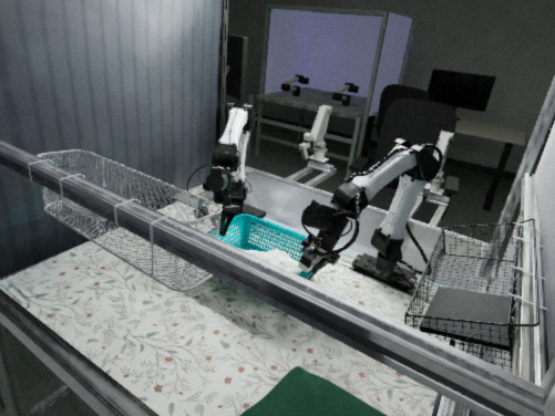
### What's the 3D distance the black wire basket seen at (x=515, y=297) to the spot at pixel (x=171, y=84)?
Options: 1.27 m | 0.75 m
1.27 m

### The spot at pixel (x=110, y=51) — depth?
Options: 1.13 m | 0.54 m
1.13 m

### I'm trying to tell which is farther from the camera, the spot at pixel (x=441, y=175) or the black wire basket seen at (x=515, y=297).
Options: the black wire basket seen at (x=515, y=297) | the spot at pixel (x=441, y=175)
the spot at pixel (x=441, y=175)

